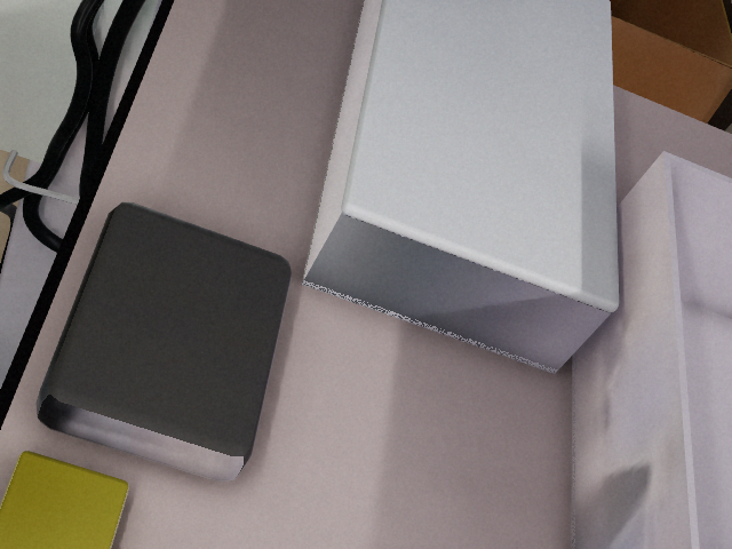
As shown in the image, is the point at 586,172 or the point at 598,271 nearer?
the point at 598,271

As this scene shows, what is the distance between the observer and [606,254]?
1.454 feet

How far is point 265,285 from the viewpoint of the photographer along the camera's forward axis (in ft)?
1.339

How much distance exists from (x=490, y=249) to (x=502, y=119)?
74 mm

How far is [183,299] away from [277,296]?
0.035 metres

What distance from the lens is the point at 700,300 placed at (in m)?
0.515

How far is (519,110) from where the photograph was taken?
1.567 feet

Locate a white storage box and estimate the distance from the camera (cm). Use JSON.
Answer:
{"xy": [394, 272], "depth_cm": 43.1}

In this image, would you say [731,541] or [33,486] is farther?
[731,541]

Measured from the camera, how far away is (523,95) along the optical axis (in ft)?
1.590

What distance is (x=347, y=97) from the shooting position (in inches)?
19.74

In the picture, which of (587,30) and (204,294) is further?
(587,30)

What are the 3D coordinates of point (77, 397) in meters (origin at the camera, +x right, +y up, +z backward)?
(-0.089, -0.038, -0.354)

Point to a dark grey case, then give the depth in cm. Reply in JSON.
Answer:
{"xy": [127, 345], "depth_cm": 37.1}

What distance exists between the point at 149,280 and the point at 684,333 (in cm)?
24.4

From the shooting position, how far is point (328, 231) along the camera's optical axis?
16.68 inches

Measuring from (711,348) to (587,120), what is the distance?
0.115 m

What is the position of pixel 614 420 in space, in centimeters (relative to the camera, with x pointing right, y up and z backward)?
(9.1, -5.3, -41.7)

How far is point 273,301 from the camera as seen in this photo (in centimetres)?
40.5
